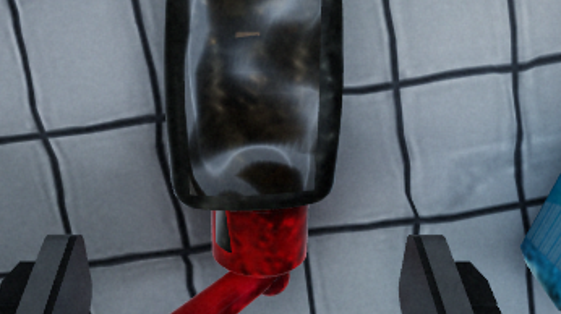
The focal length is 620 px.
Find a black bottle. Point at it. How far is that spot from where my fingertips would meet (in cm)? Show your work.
Where the fingertips would meet: pixel (245, 259), depth ≈ 13.8 cm
Black bottle: pixel (240, 70), depth ≈ 16.5 cm
Ahead = object depth - fingertip depth = 16.5 - 13.8 = 2.7 cm
Right of the fingertips ≈ -0.1 cm
Down from the fingertips ≈ -4.2 cm
Total distance = √(ahead² + right² + down²) = √(2.7² + (-0.1)² + (-4.2)²) = 5.0 cm
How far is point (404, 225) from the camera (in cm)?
20.7
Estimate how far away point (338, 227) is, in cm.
20.8
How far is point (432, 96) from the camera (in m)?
0.198
